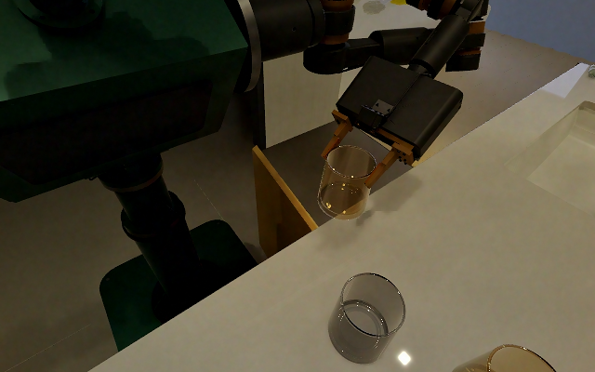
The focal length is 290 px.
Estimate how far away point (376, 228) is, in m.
0.503
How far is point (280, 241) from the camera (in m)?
1.091
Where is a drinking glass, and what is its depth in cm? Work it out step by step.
Position in the image: (341, 183)
Endpoints: (336, 219), (355, 146)
Size in the image = √((355 - 336)² + (219 - 146)²) = 75 px
True size ≈ 11.3 cm
Depth = focal length × true size / size in the image = 290 × 11.3 / 75 = 43.7 cm
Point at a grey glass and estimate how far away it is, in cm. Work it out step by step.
Position in the image: (374, 301)
Endpoints: (346, 358), (386, 278)
Size in the image = √((386 - 346)² + (358 - 278)²) = 89 px
True size ≈ 10.8 cm
Depth = focal length × true size / size in the image = 290 × 10.8 / 89 = 35.2 cm
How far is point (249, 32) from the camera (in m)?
0.382
